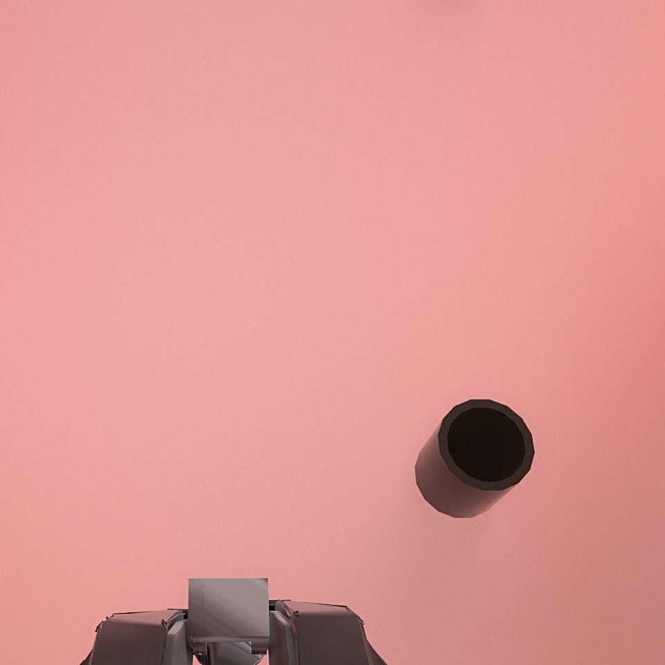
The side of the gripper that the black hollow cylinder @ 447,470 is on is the right.
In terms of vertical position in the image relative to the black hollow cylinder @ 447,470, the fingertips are further down.
